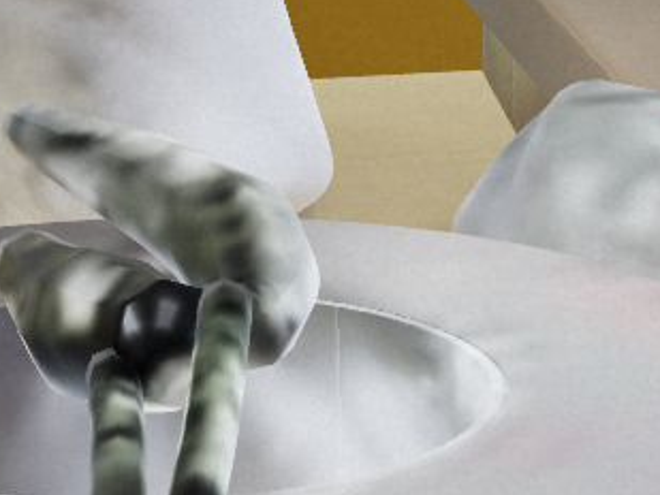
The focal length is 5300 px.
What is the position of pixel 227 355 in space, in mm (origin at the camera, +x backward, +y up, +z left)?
(-561, -11, 11)

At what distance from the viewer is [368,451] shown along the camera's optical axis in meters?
0.621

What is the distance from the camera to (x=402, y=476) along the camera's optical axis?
1.834 feet

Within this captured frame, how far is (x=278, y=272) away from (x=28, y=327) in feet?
0.103

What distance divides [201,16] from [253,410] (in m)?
0.168

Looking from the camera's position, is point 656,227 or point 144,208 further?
point 656,227

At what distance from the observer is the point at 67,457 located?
630 millimetres

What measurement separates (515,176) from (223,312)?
0.770 feet

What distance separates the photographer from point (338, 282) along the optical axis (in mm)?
628

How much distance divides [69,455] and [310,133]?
0.188 m

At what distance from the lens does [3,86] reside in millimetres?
777

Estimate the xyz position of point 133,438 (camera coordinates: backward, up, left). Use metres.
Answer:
(-0.555, -0.020, 0.021)

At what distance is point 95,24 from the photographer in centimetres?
77.8

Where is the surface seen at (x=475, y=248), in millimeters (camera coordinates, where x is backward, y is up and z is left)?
(-639, 0, -17)

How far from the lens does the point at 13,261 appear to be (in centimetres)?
60.3

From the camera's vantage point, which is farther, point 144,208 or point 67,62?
point 67,62

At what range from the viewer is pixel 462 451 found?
0.567 meters

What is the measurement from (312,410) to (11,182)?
16.4cm

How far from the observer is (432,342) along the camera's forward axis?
0.608 metres

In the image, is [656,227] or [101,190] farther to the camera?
[656,227]
